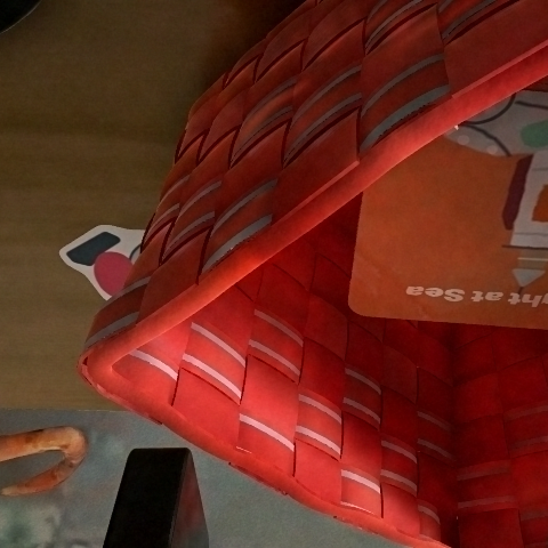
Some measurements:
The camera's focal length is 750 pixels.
Please find the distance between the spot at pixel [384, 41] and the gripper's fingertips. Roughly is fine.
approximately 7 cm
For this frame, decide whether the end effector is aligned with the spot at pixel [265, 469] to within 3 cm.
nope
Can you tell me the distance from the gripper's fingers to the spot at pixel [123, 347]? Roughly is fine.
approximately 5 cm
Along the approach vector, what's the offset from the TCP to the spot at pixel [265, 469]? Roughly is fine.
approximately 4 cm
